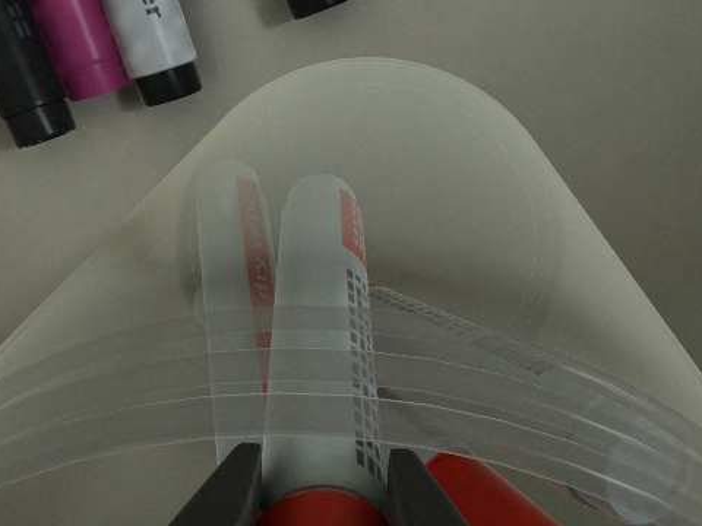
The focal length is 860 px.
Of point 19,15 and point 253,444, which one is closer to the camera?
point 253,444

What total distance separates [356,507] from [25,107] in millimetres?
131

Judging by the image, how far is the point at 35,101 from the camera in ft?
0.627

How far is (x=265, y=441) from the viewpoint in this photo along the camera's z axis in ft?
0.394

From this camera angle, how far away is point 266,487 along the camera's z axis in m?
0.111

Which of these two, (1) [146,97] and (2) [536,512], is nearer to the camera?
(2) [536,512]

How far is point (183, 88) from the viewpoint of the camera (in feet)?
0.663

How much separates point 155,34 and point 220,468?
0.126m

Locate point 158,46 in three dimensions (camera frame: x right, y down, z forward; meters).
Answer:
(-0.044, -0.050, 0.197)

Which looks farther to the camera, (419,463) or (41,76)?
(41,76)

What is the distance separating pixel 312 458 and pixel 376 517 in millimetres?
11

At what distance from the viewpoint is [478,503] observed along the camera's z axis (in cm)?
14.2

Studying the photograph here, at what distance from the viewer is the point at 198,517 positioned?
8.6 centimetres

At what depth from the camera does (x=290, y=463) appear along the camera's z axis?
110 millimetres

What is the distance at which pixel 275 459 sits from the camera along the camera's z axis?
113mm

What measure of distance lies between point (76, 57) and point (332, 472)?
13.1 cm

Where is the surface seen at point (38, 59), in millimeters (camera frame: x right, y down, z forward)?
(-70, -46, 192)
